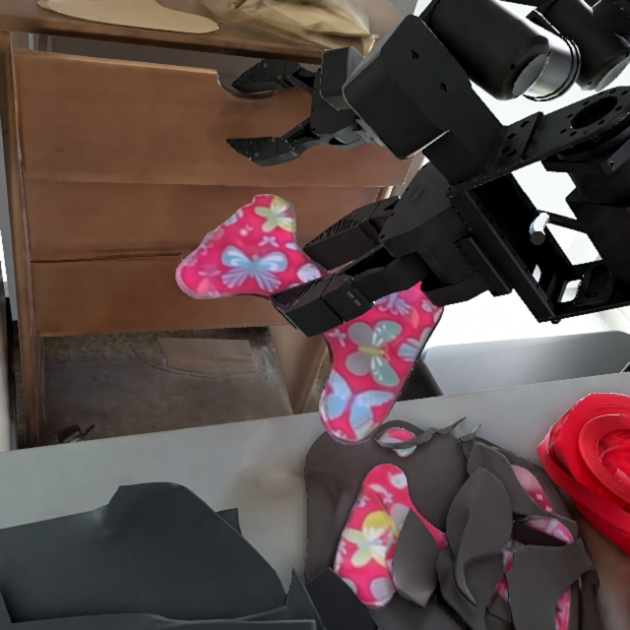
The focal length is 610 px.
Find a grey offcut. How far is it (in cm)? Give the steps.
Position in the image: (488, 510)
Edge pixels: (446, 520), (501, 548)
Apparent span = √((501 − 446)² + (548 − 520)²) = 62 px
Physical span ≈ 5.0 cm
Distance = focal length × physical span / apparent span = 610 × 5.0 / 62 = 49.2 cm
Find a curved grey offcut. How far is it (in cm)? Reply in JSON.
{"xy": [541, 567], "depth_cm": 50.4}
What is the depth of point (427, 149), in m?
0.291
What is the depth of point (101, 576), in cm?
32.7
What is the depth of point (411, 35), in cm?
28.1
